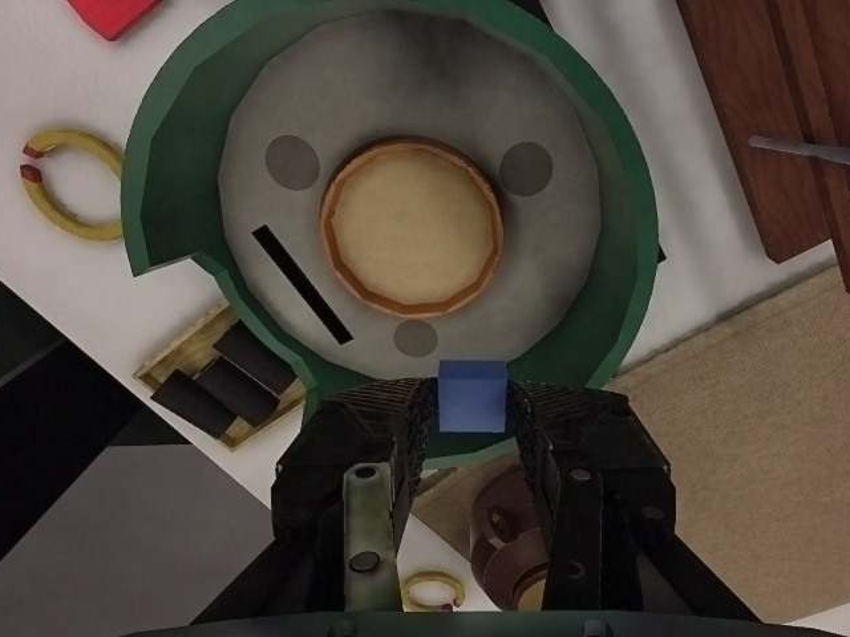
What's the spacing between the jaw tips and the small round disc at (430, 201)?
3.1 inches
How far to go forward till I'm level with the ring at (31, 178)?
3.5 inches
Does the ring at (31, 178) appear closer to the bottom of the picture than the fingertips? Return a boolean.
false
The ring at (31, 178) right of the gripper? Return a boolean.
false
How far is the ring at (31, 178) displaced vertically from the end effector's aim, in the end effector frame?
up 3.0 inches
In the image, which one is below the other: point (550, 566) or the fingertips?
point (550, 566)
